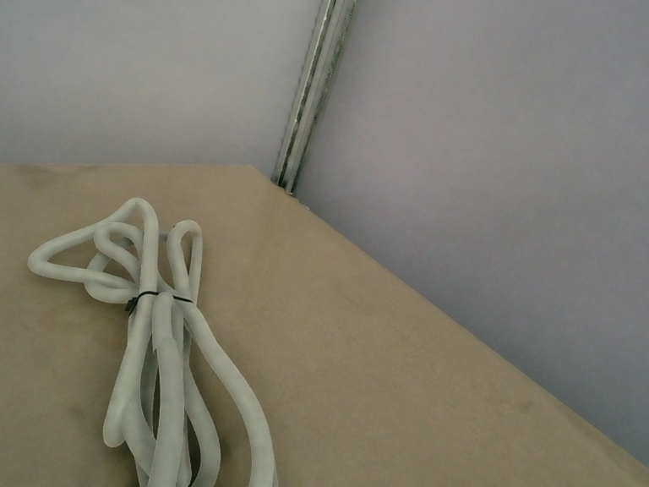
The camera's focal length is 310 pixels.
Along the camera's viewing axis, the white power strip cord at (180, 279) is 0.15 m out.
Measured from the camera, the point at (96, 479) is 0.11 m away.
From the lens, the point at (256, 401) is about 0.11 m away.
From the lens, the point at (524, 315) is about 0.31 m away.
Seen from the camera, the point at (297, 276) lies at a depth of 0.25 m.
